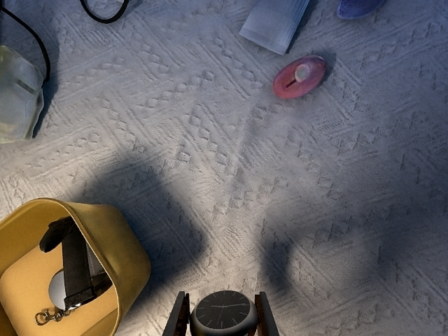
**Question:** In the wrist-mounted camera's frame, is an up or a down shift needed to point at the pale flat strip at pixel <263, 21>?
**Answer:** Up

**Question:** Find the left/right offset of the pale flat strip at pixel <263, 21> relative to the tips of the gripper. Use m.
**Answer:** Right: 0.040 m

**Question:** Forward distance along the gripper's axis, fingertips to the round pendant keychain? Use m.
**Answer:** ~0.039 m

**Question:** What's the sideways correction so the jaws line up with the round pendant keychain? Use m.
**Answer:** Left: 0.156 m

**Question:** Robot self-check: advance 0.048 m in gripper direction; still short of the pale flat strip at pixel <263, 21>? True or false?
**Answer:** True

